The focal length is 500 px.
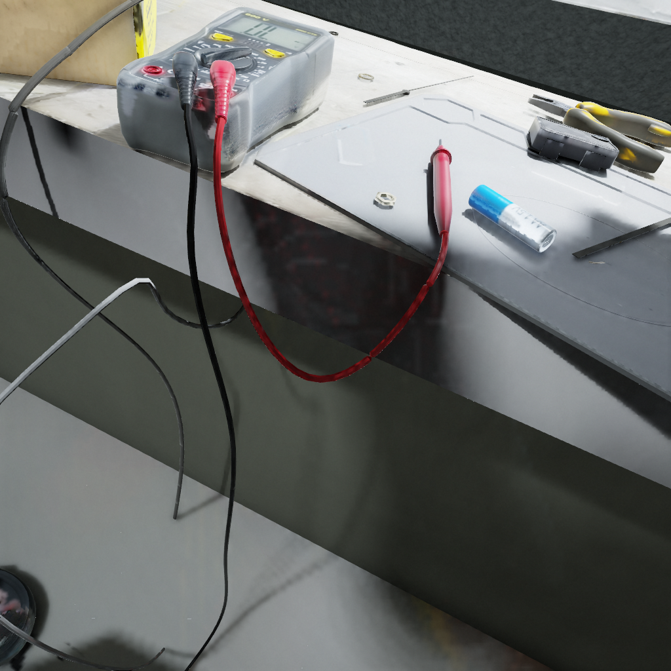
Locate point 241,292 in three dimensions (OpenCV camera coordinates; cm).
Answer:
(-4.2, -1.9, 22.3)

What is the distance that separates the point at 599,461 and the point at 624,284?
8.09 inches

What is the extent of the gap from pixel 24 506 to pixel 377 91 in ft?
2.172

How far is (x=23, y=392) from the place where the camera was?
78.4 cm

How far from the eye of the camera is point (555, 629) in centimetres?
57.6

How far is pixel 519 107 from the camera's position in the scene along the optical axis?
45.4cm

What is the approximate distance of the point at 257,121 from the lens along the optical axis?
285 mm

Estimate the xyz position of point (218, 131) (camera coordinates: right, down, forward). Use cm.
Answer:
(-5.1, -8.8, 21.8)

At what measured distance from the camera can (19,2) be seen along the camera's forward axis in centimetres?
28.9

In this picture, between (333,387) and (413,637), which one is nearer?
(333,387)

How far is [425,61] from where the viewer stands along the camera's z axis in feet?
1.674

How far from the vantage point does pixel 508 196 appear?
311mm

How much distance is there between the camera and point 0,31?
0.297 m

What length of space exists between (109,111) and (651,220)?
343mm

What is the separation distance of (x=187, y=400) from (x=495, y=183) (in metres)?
0.438

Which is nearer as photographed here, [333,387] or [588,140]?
[588,140]

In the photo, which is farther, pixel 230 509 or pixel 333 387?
pixel 333 387

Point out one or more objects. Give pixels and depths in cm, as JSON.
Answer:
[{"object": "small yellow black pliers", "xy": [651, 133], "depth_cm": 43.4}, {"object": "black clock movement", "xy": [591, 145], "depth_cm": 35.5}, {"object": "dark grey cable", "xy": [12, 115], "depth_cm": 28.4}, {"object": "blue white aa battery", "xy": [533, 225], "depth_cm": 26.0}]
